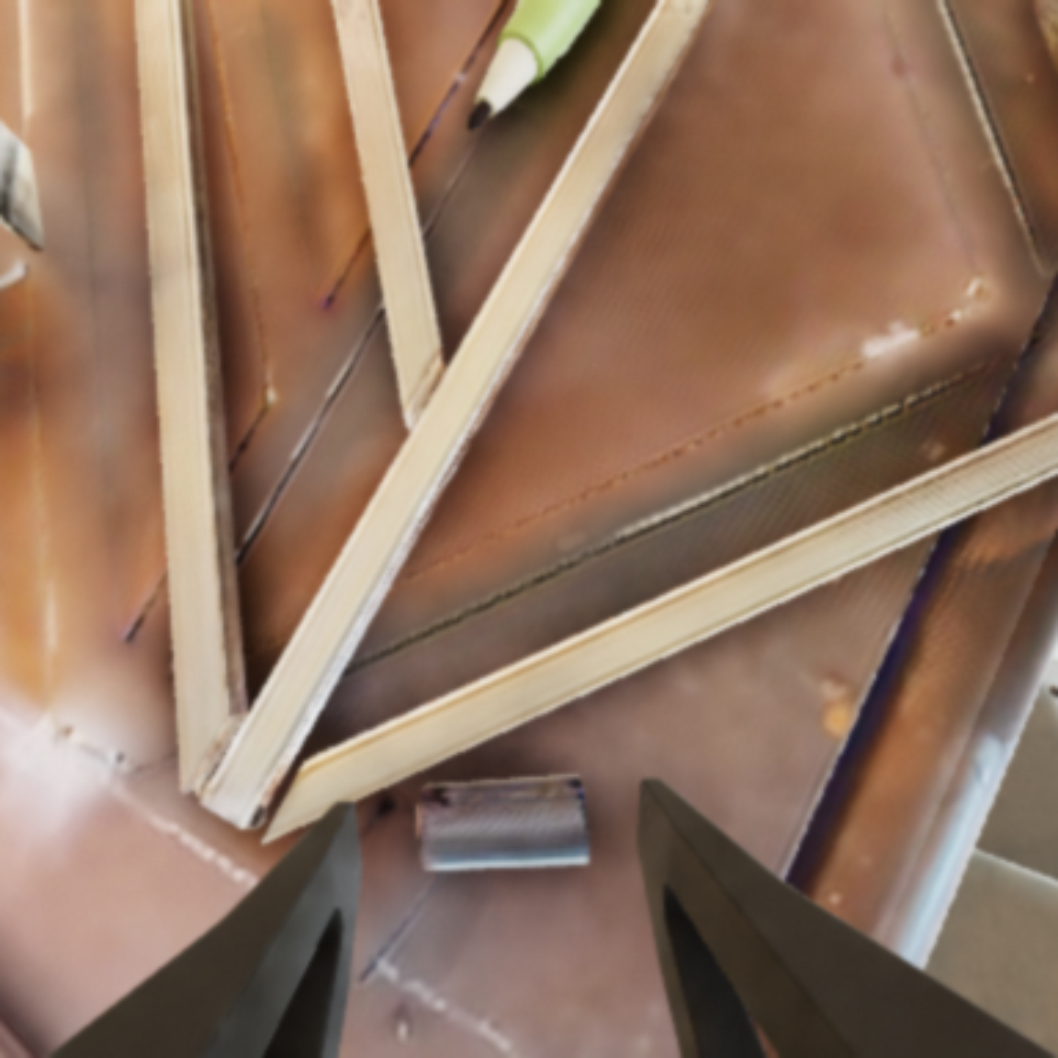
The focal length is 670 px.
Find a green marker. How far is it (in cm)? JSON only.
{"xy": [535, 42], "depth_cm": 17.3}
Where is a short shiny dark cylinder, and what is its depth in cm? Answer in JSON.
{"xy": [530, 822], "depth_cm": 13.6}
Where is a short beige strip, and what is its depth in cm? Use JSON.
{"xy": [362, 70], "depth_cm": 17.7}
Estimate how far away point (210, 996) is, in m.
0.061
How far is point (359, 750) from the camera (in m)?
0.145
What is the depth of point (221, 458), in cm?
16.6
